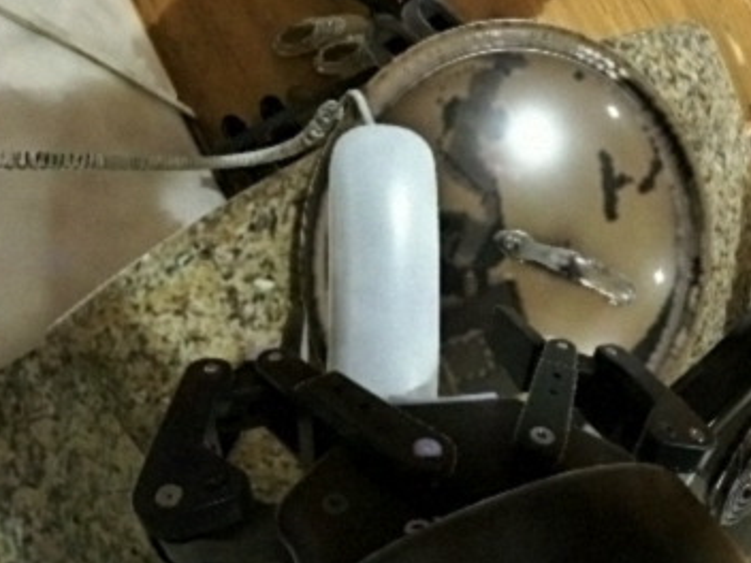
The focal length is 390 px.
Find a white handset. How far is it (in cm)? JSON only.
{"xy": [397, 342], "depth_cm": 16.5}
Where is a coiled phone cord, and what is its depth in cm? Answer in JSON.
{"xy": [114, 161], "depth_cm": 28.2}
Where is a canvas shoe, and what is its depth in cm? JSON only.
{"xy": [314, 35], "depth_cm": 85.4}
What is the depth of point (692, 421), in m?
0.072
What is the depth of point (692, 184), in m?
0.200
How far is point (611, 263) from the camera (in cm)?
20.1
